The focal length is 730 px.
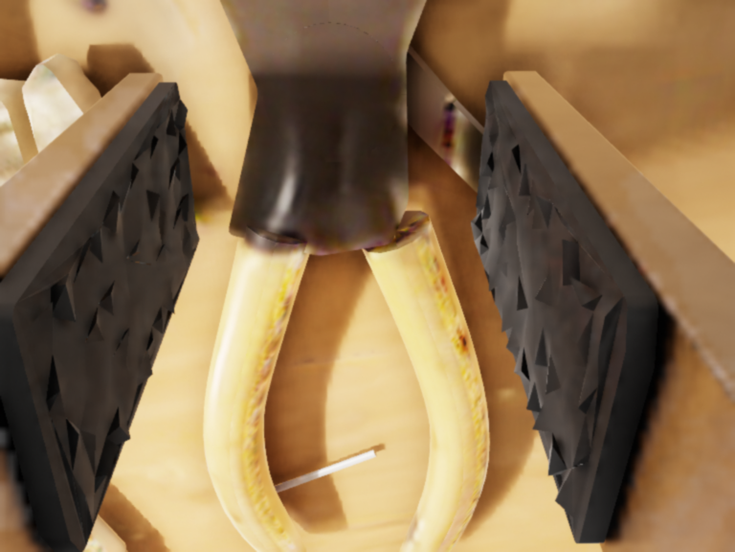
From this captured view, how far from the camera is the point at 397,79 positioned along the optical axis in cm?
8.9

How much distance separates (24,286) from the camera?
47mm

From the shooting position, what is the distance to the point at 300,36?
8.7 cm

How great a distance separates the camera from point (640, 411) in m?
0.048

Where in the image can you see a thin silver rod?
[297,482]

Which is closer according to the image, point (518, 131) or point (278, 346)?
point (518, 131)

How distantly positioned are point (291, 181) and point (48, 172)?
1.50 inches

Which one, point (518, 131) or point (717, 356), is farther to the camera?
point (518, 131)

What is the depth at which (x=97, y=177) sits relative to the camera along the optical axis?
2.46 inches

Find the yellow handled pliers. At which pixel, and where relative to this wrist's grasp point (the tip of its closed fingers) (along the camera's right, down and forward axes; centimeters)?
[344,74], offset (0.1, -1.0, -0.6)

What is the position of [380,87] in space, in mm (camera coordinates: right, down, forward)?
(2, -23, 90)

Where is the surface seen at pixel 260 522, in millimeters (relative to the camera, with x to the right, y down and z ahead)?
(-19, 44, 130)

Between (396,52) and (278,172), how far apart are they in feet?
0.070

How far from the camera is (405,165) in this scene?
0.094 m

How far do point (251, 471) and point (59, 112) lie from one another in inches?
2.54

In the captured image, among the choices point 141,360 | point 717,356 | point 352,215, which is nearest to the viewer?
point 717,356

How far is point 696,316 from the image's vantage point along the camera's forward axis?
0.140 feet

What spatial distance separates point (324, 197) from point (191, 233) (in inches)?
0.70

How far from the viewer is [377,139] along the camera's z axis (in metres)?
0.092
